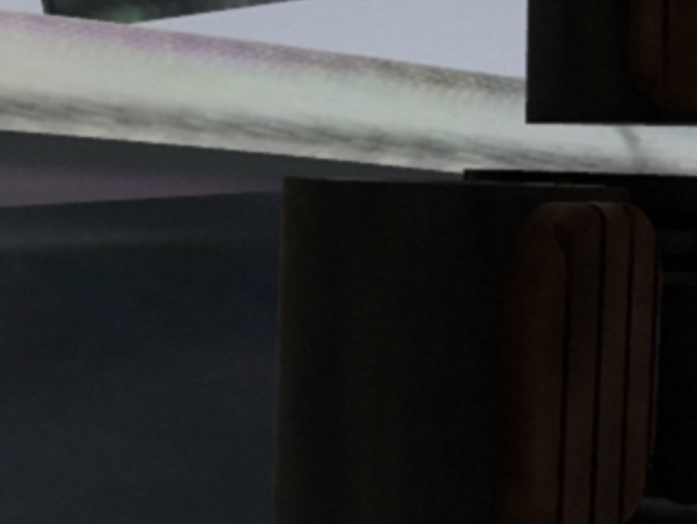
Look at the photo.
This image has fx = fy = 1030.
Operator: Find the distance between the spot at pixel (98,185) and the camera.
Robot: About 141 mm
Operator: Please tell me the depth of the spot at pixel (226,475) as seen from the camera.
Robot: About 105 mm
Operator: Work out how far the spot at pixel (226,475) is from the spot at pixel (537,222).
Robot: About 63 mm
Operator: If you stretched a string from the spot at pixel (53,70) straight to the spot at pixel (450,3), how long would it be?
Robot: About 70 mm
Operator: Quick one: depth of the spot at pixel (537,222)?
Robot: About 50 mm
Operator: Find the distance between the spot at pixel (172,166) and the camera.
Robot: About 143 mm
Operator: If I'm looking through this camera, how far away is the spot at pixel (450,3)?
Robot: About 138 mm
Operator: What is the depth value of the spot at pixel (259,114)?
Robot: About 91 mm
